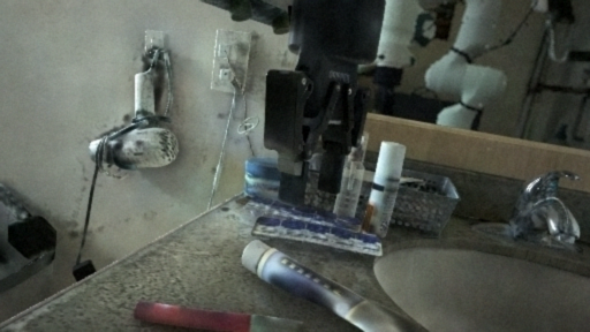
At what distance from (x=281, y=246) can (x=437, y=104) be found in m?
0.397

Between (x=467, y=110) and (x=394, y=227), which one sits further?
(x=467, y=110)

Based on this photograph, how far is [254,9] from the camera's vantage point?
366 mm

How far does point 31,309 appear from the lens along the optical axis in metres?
0.287

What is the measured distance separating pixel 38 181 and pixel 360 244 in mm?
847

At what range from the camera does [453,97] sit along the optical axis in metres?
0.686

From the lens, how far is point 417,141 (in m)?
0.696

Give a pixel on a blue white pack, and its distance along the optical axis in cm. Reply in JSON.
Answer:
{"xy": [270, 231], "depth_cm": 46.8}

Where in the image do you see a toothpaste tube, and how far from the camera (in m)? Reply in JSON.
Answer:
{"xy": [364, 315], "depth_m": 0.323}

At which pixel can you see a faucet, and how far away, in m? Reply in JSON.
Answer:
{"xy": [557, 219], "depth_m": 0.507}

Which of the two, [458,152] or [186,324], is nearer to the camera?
[186,324]

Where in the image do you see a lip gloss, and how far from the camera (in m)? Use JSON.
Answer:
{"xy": [229, 322], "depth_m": 0.295}

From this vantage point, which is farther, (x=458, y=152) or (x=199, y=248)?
(x=458, y=152)

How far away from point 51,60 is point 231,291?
31.76 inches

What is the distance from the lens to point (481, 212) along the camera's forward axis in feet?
2.267

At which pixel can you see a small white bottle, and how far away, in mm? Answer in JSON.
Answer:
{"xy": [382, 213], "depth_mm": 530}

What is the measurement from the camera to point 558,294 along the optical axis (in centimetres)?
57.6

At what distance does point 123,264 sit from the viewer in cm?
37.0

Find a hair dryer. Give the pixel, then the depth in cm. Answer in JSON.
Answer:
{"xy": [134, 145], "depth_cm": 79.1}

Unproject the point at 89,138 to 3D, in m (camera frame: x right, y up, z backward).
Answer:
(-0.456, 0.060, -0.907)

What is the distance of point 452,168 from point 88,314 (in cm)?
58.4

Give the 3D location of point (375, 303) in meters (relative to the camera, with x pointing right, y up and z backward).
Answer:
(0.068, -0.117, -0.347)

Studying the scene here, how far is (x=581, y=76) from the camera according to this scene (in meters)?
0.632
